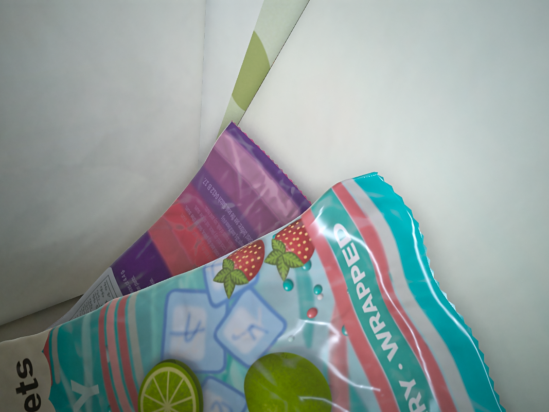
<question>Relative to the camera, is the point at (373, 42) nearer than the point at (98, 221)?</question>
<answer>yes</answer>
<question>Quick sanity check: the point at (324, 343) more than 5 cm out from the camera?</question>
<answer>yes</answer>
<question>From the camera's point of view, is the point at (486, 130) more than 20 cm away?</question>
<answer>no</answer>
